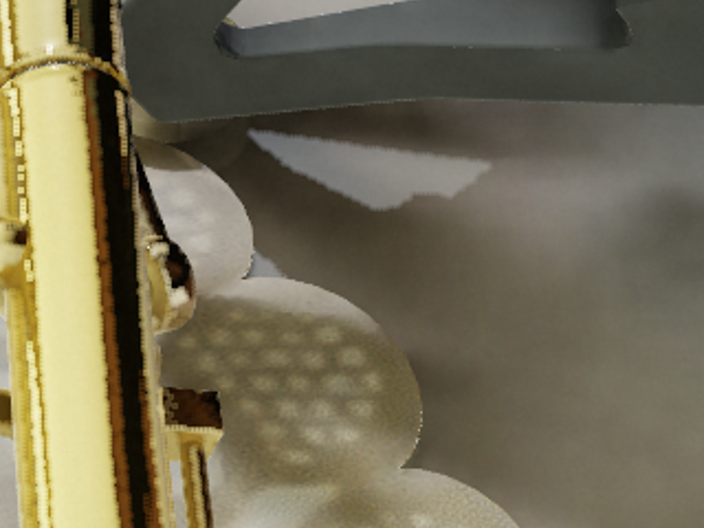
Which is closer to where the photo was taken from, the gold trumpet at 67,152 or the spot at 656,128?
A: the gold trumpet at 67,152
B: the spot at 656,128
A
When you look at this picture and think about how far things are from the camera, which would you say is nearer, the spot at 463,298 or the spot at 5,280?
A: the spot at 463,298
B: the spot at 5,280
B
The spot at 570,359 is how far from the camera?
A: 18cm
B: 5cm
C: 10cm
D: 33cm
D
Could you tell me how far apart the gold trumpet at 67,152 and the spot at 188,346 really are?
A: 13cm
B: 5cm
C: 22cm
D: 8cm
D
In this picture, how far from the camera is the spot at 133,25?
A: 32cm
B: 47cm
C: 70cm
A
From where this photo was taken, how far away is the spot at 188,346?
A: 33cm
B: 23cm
A
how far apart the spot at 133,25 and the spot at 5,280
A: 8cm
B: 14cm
A
